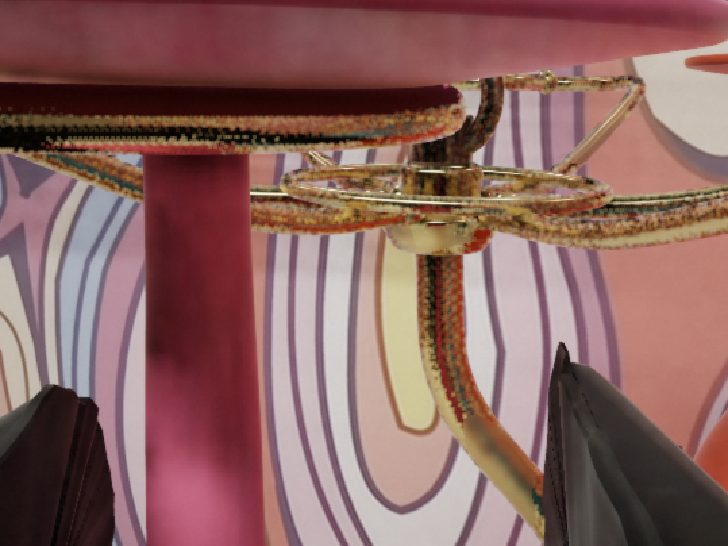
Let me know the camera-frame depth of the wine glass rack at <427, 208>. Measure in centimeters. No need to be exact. 16 centimeters.
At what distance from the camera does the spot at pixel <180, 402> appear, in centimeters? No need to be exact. 8 centimeters.
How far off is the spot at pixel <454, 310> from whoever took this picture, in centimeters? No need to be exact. 18 centimeters.
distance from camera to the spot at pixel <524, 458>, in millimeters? 192 millimeters.
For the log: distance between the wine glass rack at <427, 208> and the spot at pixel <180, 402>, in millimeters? 84 millimeters.
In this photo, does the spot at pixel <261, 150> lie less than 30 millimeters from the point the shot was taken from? Nope.
